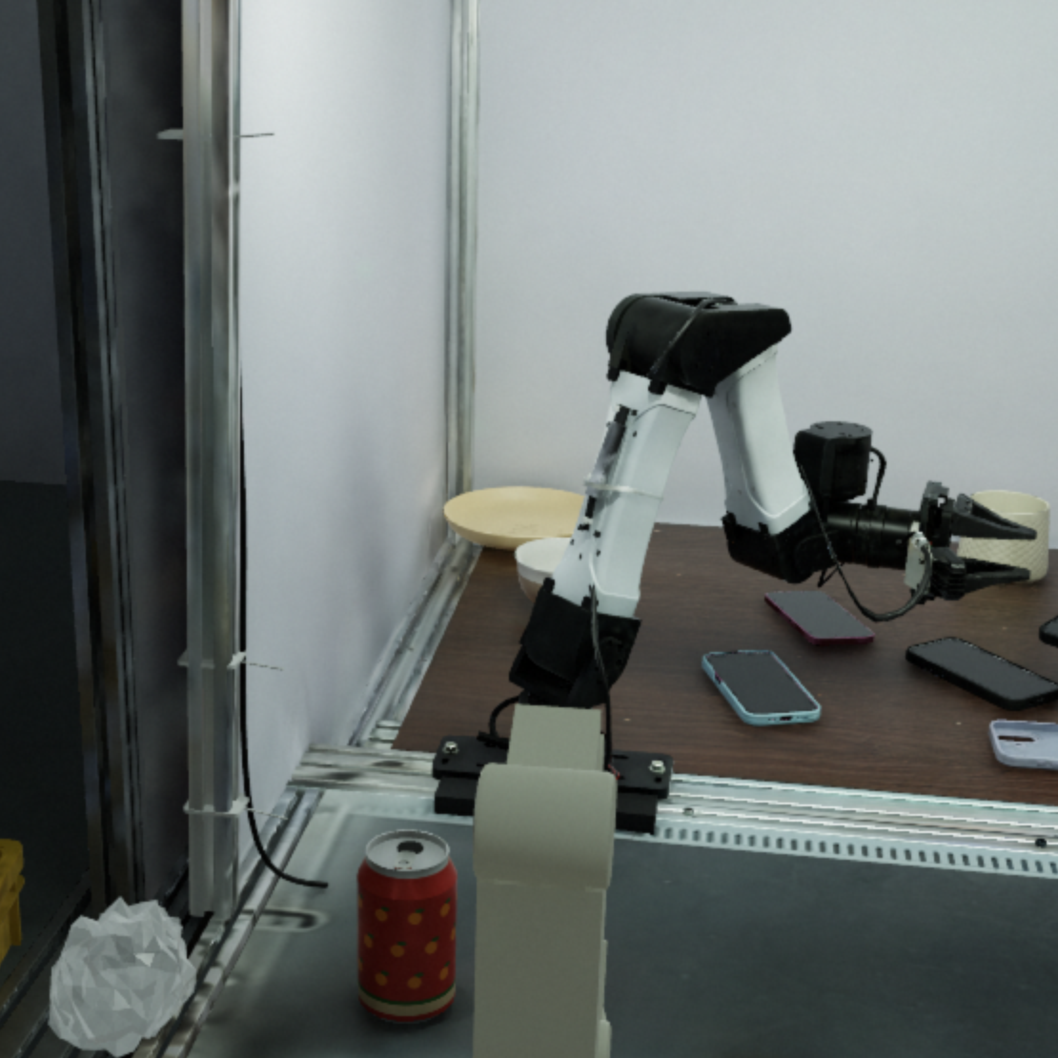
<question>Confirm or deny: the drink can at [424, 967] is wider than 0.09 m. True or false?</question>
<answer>false</answer>
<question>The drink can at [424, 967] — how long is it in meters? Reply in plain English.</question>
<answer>The physical length of the drink can at [424, 967] comes to roughly 0.13 m.</answer>
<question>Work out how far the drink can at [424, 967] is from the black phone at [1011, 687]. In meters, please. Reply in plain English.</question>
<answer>The actual distance between the drink can at [424, 967] and the black phone at [1011, 687] is close to 0.79 m.</answer>
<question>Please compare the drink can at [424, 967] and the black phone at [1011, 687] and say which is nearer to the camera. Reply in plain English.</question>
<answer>Of the two, the drink can at [424, 967] and the black phone at [1011, 687], the one nearest the camera is the drink can.</answer>
